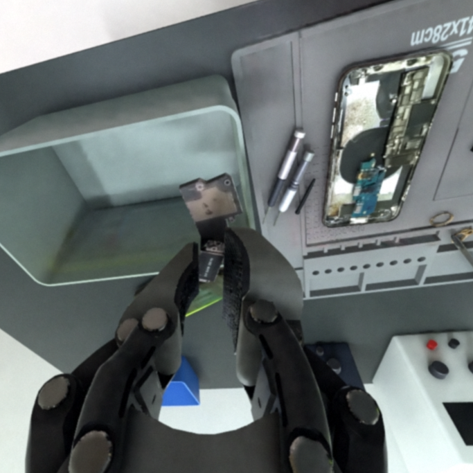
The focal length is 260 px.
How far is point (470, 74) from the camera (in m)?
0.175
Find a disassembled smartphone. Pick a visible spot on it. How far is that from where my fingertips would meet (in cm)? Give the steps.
Where the fingertips would meet: pixel (212, 246), depth: about 13.1 cm
Disassembled smartphone: pixel (388, 120), depth: about 19.3 cm
Forward = object depth - fingertip depth = 19.3 - 13.1 = 6.2 cm
Right of the fingertips: about 13.4 cm
Down from the fingertips: about -8.8 cm
Distance = sqrt(forward^2 + right^2 + down^2) = sqrt(6.2^2 + 13.4^2 + (-8.8)^2) = 17.2 cm
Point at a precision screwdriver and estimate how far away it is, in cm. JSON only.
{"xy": [289, 194], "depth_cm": 23.0}
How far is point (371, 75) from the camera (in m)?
0.175
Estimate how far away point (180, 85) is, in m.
0.174
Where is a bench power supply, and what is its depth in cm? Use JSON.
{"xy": [450, 389], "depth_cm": 33.6}
